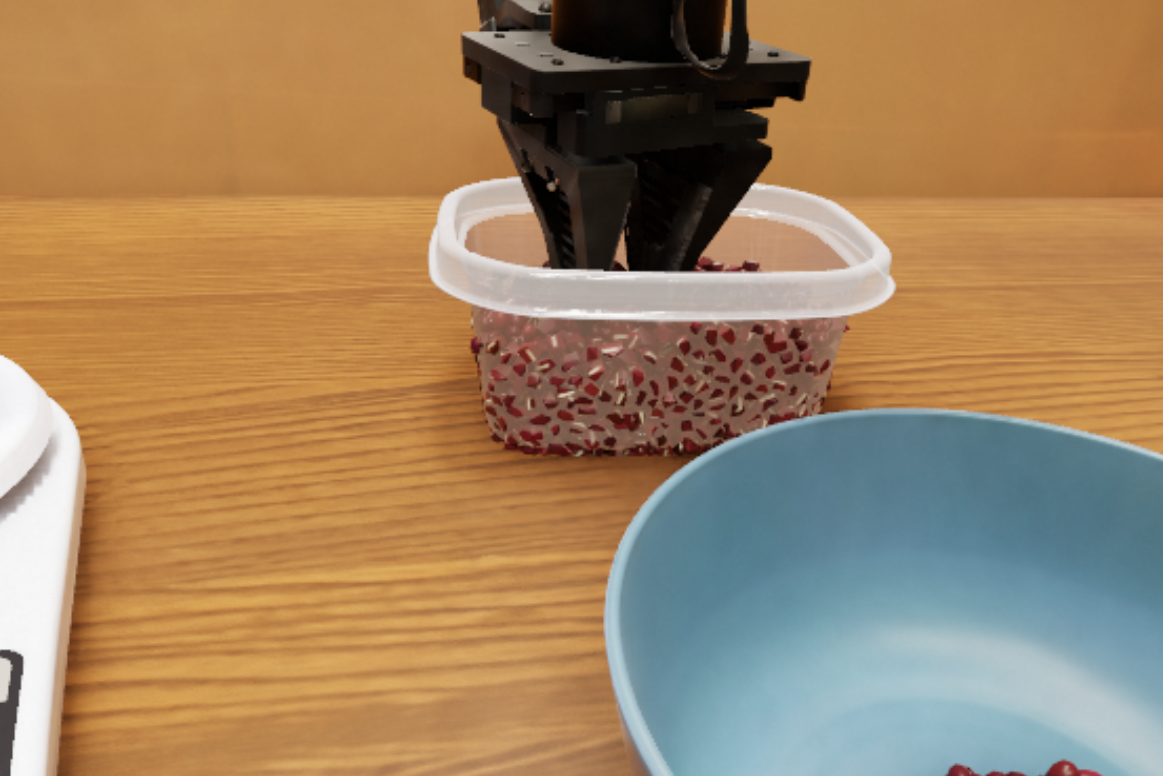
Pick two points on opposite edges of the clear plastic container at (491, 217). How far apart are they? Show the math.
True size ≈ 12.9 cm
Edge pixels: (471, 311), (847, 321)
Size in the image = √((847 − 471)² + (321 − 311)²) = 376 px
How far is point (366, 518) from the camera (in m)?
0.308
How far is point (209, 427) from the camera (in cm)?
35.0
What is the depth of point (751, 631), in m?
0.243
